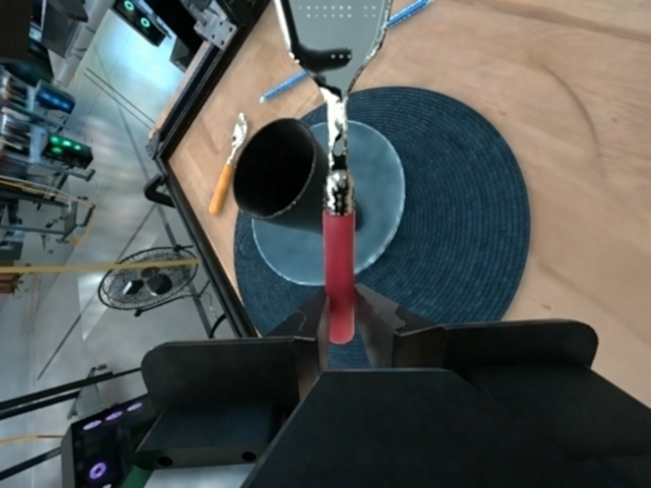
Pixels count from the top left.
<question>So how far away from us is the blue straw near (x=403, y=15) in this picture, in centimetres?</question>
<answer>Approximately 26.9 cm.</answer>
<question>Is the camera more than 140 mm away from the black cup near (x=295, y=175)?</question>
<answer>Yes.</answer>
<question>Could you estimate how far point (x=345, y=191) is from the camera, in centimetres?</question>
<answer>Approximately 6.0 cm.</answer>
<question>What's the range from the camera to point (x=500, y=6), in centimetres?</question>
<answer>Approximately 22.3 cm.</answer>
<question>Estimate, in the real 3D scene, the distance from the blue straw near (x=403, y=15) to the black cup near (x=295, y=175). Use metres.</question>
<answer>Approximately 0.272 m.</answer>
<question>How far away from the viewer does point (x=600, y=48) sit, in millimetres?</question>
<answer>Approximately 181 mm.</answer>
